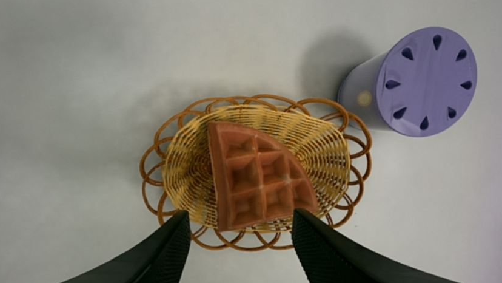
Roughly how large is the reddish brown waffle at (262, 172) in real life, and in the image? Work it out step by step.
Physical size ≈ 7.1 cm
Edges: (213, 177), (303, 168)
Apparent size = √((303 − 213)² + (177 − 168)²) = 90 px
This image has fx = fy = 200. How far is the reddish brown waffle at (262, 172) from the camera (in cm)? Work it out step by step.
Distance from the camera = focal length × physical size / apparent size = 200 × 7.1 / 90 = 15.8 cm
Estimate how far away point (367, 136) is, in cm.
14.9
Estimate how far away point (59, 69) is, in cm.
16.9
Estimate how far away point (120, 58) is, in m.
0.171
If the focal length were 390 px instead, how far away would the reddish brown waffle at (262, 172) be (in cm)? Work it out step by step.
Distance from the camera = focal length × physical size / apparent size = 390 × 7.1 / 90 = 30.8 cm
